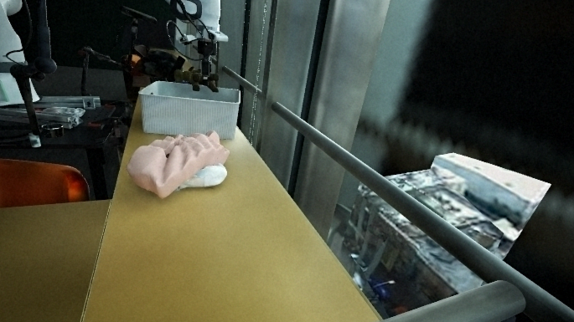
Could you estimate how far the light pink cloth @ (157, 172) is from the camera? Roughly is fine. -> 63 cm
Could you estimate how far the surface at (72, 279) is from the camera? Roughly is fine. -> 45 cm
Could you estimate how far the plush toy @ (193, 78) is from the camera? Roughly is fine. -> 105 cm
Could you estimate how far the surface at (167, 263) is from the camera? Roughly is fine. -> 51 cm
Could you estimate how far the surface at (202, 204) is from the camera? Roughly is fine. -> 70 cm
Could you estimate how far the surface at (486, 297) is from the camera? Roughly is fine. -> 31 cm
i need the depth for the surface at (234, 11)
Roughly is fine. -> 178 cm
